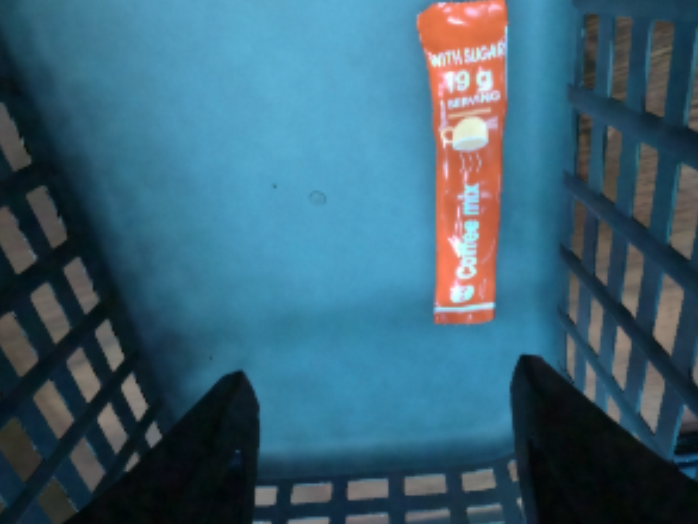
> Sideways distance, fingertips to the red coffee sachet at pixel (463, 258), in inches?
Looks like 1.9 in to the right.
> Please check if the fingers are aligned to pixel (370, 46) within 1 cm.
No.
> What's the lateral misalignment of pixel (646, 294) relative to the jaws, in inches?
About 3.7 in to the right.
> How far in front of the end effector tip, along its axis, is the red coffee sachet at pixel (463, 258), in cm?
Something like 14.1 cm.
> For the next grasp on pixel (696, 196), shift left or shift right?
Pixel (696, 196)? right.
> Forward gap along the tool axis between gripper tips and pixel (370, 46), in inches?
Pixel (370, 46): 6.4 in.
